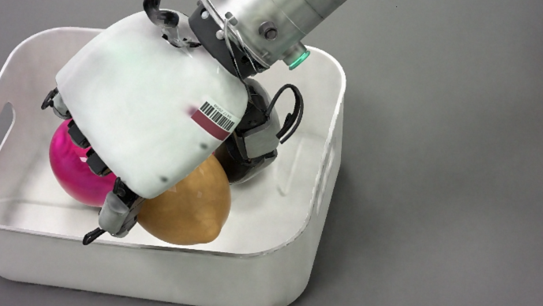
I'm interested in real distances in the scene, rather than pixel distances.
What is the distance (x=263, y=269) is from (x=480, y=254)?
0.595ft

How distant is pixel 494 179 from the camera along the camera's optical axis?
92.6cm

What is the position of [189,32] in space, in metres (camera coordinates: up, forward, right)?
(0.067, 0.643, -0.046)

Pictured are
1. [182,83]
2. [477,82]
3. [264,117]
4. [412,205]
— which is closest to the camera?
[182,83]

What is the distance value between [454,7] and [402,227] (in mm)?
262

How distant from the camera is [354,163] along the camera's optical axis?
95.5 cm

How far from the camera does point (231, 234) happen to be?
36.04 inches

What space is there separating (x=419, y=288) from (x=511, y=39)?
0.28 m

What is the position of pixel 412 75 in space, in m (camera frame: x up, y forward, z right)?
(0.068, 1.016, 0.123)

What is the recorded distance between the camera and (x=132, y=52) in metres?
0.65

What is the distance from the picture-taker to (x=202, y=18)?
0.64m

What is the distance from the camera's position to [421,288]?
0.86m

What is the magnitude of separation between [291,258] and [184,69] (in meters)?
0.21

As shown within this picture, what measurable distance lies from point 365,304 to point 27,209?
0.29 metres

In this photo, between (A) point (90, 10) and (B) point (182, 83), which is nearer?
(B) point (182, 83)

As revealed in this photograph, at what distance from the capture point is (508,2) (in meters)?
1.07

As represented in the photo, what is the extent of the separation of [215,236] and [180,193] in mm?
37

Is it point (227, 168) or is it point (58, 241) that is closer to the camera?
point (227, 168)

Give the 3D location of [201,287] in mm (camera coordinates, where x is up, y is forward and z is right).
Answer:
(-97, 837, -50)

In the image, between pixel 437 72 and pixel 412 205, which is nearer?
pixel 412 205

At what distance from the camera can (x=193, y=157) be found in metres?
0.65

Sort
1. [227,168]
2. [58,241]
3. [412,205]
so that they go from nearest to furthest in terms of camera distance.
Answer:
[227,168] < [58,241] < [412,205]

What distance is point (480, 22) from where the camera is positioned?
1.05m
